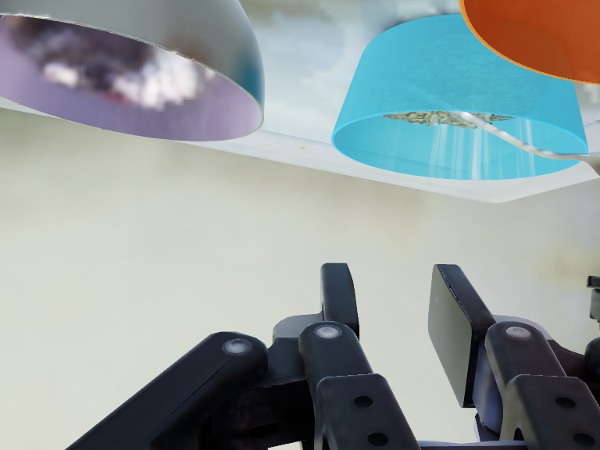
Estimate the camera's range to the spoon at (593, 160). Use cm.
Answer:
Depth: 27.9 centimeters.
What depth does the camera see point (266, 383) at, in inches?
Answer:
Estimated at 4.7 inches.
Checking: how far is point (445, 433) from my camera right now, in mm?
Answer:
Approximately 674 millimeters.
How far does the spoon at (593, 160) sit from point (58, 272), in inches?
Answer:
It's about 19.5 inches.
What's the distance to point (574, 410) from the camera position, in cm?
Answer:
Maybe 9.5 centimeters.
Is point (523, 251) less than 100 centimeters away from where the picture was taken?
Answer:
yes
